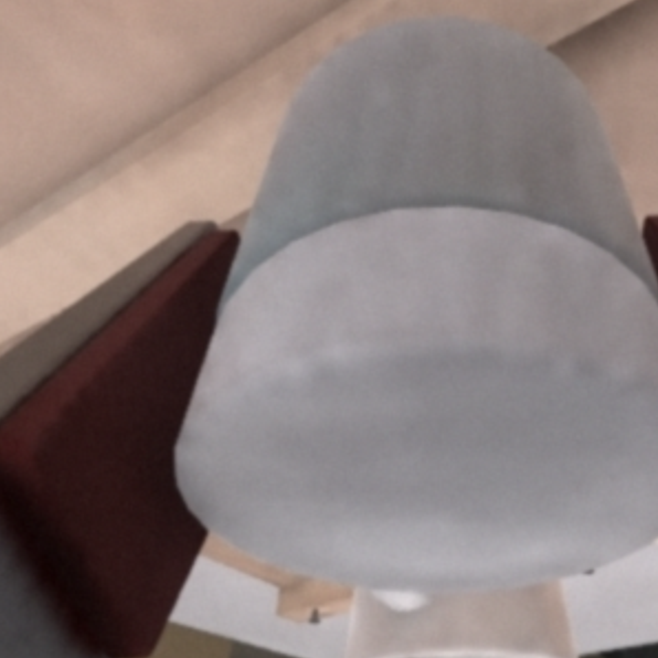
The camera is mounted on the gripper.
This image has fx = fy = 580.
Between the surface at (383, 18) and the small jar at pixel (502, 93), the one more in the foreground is the small jar at pixel (502, 93).
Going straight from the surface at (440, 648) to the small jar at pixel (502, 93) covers 17 centimeters.
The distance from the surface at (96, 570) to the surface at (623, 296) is 4 centimeters.
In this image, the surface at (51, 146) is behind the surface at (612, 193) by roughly 11 centimeters.
